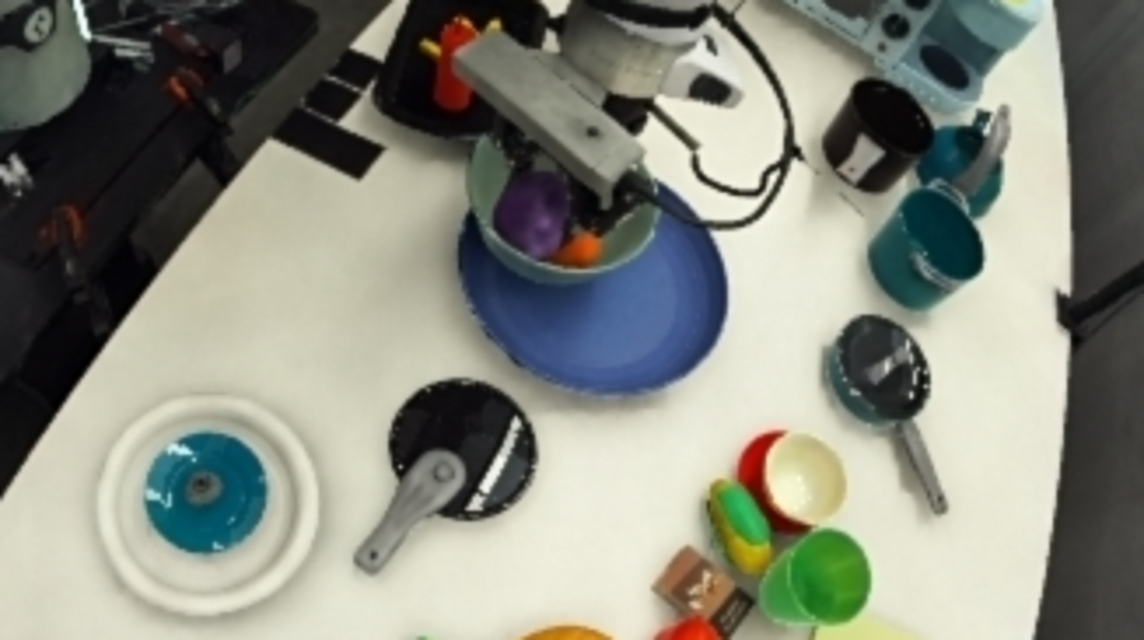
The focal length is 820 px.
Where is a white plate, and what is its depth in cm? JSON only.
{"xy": [138, 540], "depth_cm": 59.4}
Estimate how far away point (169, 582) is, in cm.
58.2
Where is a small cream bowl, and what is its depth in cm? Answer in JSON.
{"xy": [806, 498], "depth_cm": 68.3}
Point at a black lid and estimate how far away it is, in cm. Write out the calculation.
Position in the image: (460, 449)
Opposite edges: (402, 409), (456, 520)
Size in pixels = sqrt((456 - 402)**2 + (520 - 409)**2) = 123 px
Physical size ~ 10.1 cm
Depth = focal length * physical size / size in pixels = 820 * 10.1 / 123 = 67.3 cm
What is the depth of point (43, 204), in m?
0.739
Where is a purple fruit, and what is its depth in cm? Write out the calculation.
Position in the image: (519, 204)
Opposite edges: (531, 171), (531, 258)
Size in pixels = 258 - 171 = 87 px
Physical size ~ 7.1 cm
Depth = focal length * physical size / size in pixels = 820 * 7.1 / 87 = 66.9 cm
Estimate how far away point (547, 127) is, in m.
0.473
